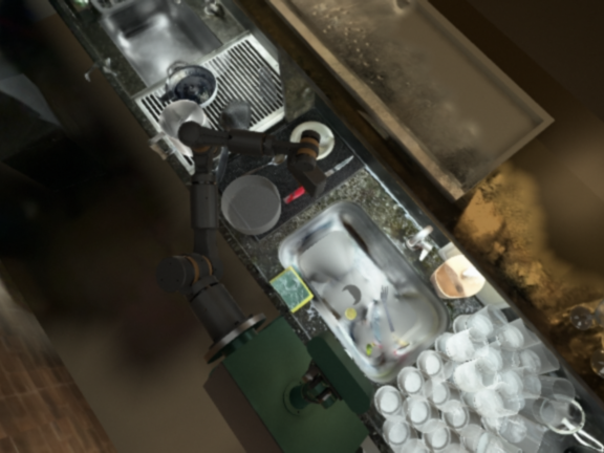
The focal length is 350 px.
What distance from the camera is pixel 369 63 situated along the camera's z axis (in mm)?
813

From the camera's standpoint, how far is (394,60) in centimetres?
81.5

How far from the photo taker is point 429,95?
0.783 meters

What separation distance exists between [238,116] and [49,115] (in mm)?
1231

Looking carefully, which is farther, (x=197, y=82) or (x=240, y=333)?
(x=197, y=82)

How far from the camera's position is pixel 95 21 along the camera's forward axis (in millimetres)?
1450

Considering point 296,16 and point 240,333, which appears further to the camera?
point 296,16

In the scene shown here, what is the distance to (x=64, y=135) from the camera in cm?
185.3

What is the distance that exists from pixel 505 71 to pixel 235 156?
0.869 metres

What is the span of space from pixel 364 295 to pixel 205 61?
1.088 metres

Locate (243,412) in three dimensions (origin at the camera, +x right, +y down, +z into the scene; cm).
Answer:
(-12.1, 39.4, 74.2)

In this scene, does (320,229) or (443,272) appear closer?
(443,272)

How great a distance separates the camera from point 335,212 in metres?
1.308

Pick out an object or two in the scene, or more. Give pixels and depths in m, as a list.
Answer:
- round dark container [189, 78]: 1.346 m
- rectangular tray [428, 109]: 0.772 m
- leaning glass [517, 382]: 0.875 m

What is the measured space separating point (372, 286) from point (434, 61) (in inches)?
31.34

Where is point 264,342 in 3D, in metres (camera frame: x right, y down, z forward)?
(-0.081, 0.257, 0.773)

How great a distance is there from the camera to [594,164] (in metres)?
0.747

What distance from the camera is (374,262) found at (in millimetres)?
1318
